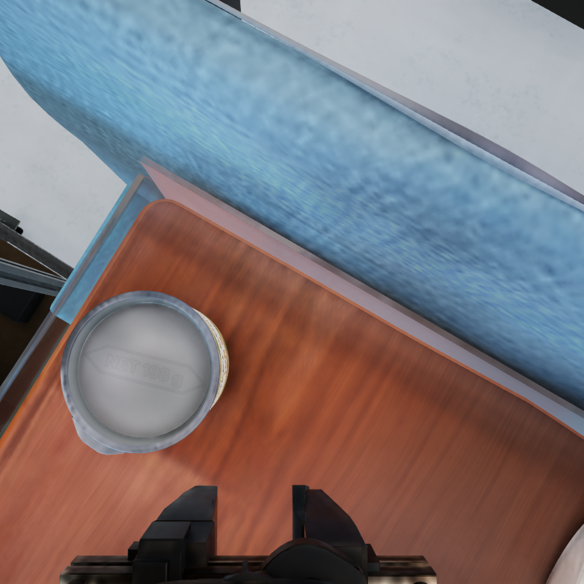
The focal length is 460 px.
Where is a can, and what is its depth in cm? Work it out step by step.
Position in the image: (117, 365)
Opposite edges: (64, 397), (225, 343)
Apparent size = sqrt((225 - 64)^2 + (397 - 343)^2) = 170 px
Physical size: about 7.1 cm
Distance = focal length * physical size / apparent size = 460 * 7.1 / 170 = 19.2 cm
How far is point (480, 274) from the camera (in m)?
0.166
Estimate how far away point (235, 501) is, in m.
0.238
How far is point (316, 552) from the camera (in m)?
0.116
